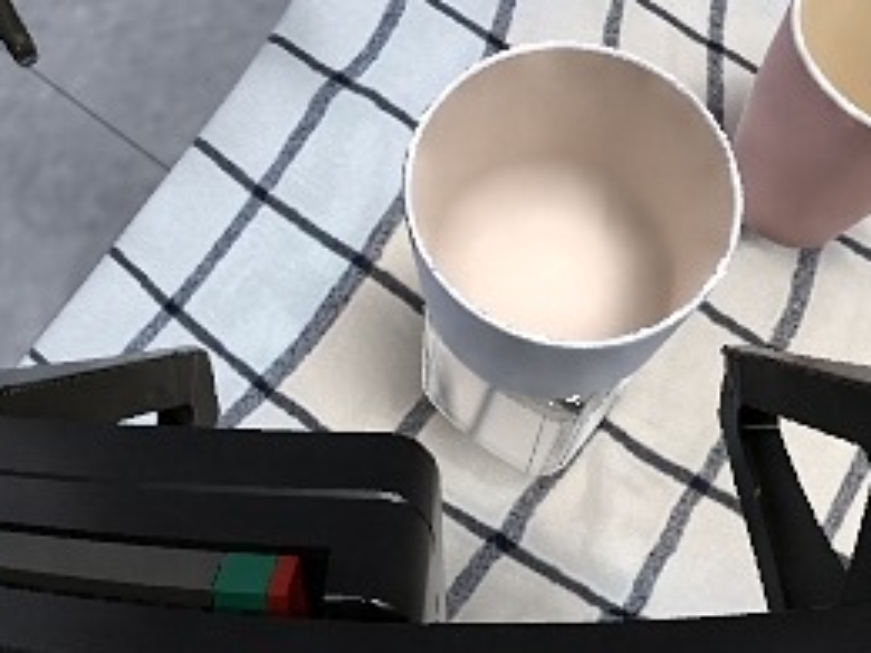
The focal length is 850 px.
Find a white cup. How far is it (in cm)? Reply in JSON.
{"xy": [500, 185], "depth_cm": 22.9}
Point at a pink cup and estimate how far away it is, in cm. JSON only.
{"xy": [798, 199], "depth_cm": 29.1}
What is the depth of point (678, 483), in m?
0.306
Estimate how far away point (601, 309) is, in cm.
22.6
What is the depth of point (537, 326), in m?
0.224
